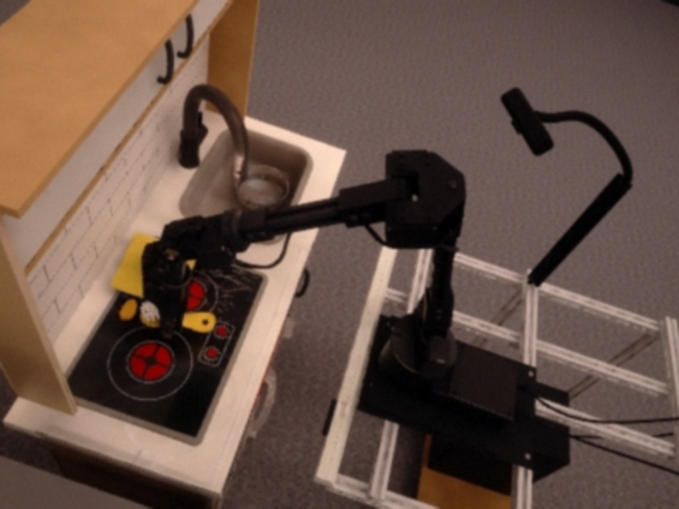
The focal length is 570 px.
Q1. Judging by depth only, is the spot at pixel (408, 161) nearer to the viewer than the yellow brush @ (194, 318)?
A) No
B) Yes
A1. B

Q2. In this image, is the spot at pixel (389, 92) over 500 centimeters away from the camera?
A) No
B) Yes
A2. A

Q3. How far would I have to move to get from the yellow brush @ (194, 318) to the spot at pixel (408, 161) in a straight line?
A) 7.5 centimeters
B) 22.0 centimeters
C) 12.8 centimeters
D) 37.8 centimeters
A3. D

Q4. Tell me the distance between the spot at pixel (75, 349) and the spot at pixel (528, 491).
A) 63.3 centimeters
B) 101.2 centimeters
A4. A

